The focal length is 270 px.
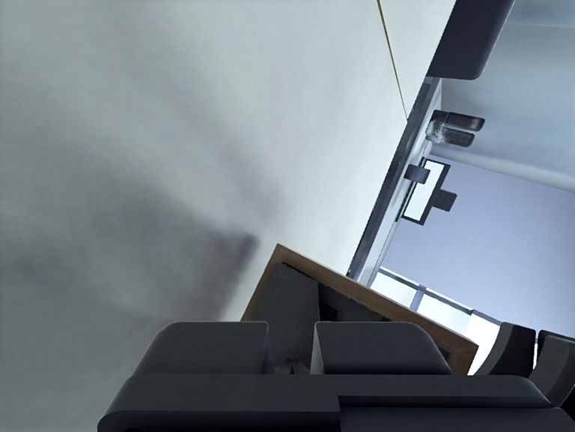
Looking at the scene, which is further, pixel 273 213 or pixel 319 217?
pixel 319 217

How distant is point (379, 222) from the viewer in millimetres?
1177

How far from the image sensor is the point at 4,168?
0.07 metres

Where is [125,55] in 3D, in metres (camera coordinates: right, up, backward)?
(-0.050, 0.049, -0.082)

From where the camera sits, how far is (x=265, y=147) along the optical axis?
16.2 centimetres

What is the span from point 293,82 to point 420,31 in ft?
1.07

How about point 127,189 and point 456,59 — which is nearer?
point 127,189

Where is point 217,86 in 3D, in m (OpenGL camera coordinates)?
(-0.030, 0.056, -0.115)

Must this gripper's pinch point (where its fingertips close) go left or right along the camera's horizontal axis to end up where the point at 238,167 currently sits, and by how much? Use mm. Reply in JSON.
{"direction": "left", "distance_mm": 30}

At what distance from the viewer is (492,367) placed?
0.483ft

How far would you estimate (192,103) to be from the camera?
10.8 cm

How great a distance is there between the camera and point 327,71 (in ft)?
0.63

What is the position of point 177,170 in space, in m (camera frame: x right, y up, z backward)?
(-0.047, 0.019, -0.114)

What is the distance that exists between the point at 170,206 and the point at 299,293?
0.09 m

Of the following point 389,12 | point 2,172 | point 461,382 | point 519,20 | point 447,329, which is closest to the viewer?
point 461,382

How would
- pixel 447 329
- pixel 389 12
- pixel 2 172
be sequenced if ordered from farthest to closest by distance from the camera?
pixel 389 12
pixel 447 329
pixel 2 172

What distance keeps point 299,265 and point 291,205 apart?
0.233 feet

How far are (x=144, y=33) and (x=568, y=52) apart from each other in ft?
4.24

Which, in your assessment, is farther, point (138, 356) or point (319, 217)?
point (319, 217)

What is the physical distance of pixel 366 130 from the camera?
0.33 meters

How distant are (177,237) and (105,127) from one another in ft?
0.19

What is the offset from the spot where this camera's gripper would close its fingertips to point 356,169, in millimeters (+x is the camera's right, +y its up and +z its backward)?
(93, 145, -218)

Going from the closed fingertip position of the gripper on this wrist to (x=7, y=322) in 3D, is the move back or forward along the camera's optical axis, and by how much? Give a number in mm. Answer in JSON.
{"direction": "back", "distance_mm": 64}

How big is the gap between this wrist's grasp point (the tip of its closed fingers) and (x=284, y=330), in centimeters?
1.8

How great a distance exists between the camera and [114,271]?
0.11 metres

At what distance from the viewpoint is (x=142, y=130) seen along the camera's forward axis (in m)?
0.10
